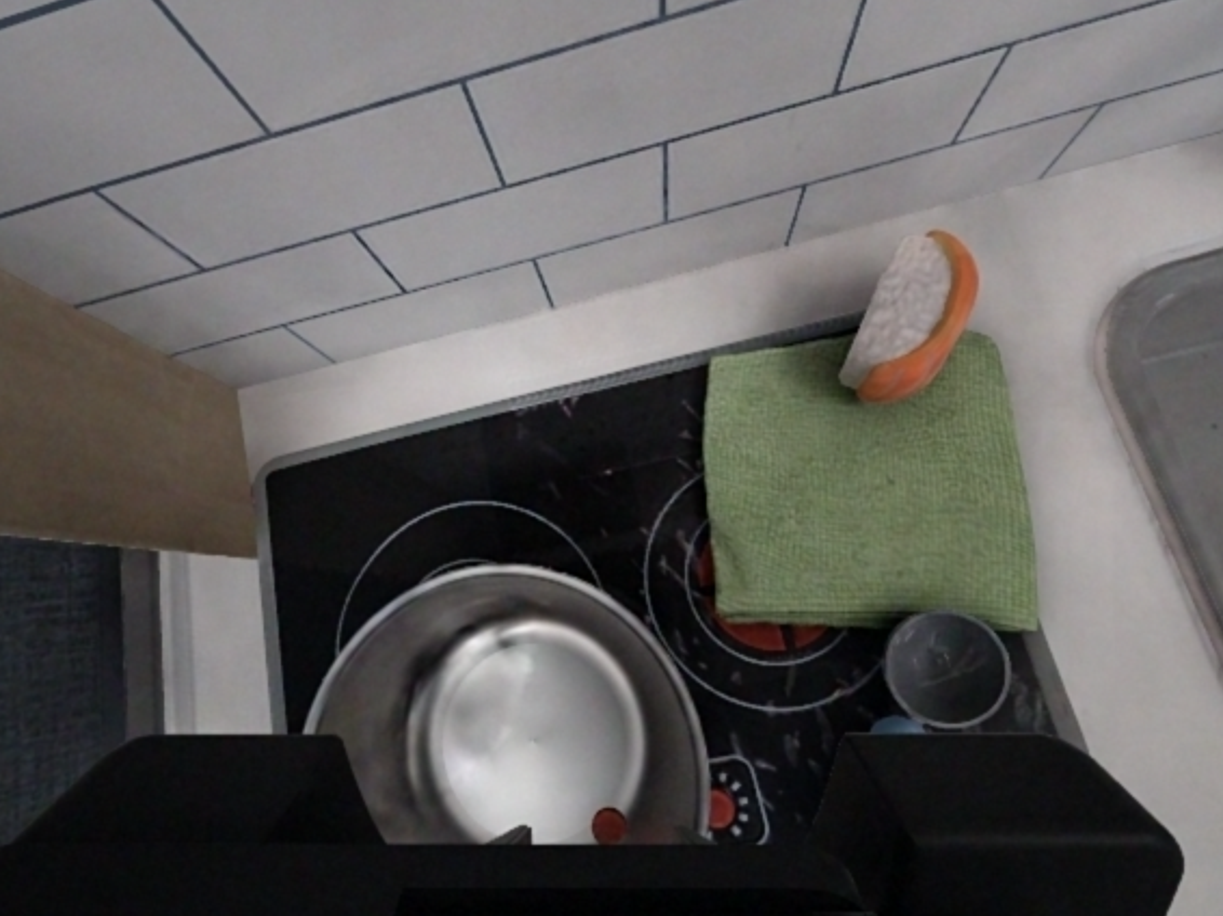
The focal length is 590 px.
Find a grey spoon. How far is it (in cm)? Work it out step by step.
Location: (960, 655)
Endpoints: (941, 609), (941, 727)
Size in the image = 727 − 609 = 118 px
Actual size ≈ 3.6 cm
Depth = focal length × actual size ÷ size in the image = 590 × 3.6 ÷ 118 = 18.0 cm
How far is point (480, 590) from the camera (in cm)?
19.6
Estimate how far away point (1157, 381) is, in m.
0.272
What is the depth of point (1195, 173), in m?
0.225
